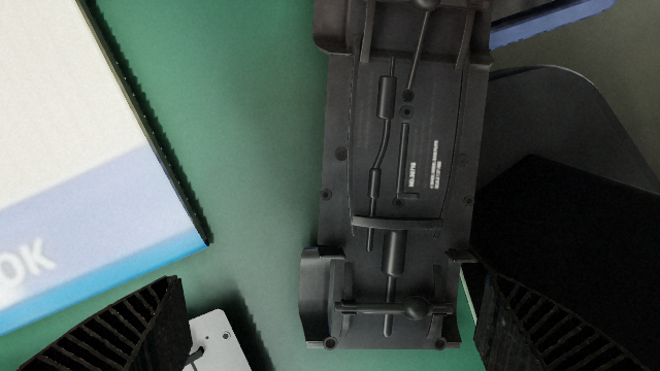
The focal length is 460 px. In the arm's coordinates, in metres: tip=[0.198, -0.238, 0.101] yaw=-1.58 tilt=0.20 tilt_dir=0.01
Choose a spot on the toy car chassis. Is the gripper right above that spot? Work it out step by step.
Toy car chassis: pixel (408, 206)
Where the gripper would land: (332, 242)
Offset right in the image ≈ 0.033 m
Offset up in the image ≈ 0.015 m
Image right, in the arm's axes = (cos(yaw), sin(yaw)) = (cos(-1.58), sin(-1.58)) = (-0.009, -1.000)
Image up, in the arm's axes = (-sin(yaw), cos(yaw)) = (1.000, -0.009)
Move = offset right · image right + offset up · image up = 0.033 · (-0.009, -1.000) + 0.015 · (1.000, -0.009) = (0.015, -0.033) m
Target = tip + move = (0.198, -0.238) + (0.015, -0.033) = (0.213, -0.271) m
Distance to move = √(0.015² + (-0.033)²) = 0.036 m
Lined up (within 0.02 m)? 0.036 ≥ 0.02, so no
